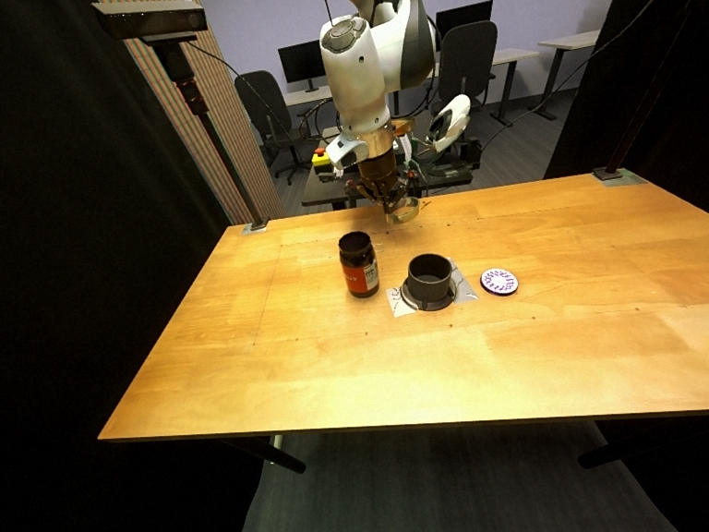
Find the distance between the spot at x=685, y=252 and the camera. approximately 47.4 centimeters
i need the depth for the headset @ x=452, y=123 approximately 79.6 centimeters
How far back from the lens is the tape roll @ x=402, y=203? approximately 63.2 centimeters
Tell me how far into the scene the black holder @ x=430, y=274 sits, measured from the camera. approximately 53.1 centimeters
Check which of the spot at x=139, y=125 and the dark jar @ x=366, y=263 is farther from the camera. the spot at x=139, y=125
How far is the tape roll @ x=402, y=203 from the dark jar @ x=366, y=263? approximately 25.6 centimeters
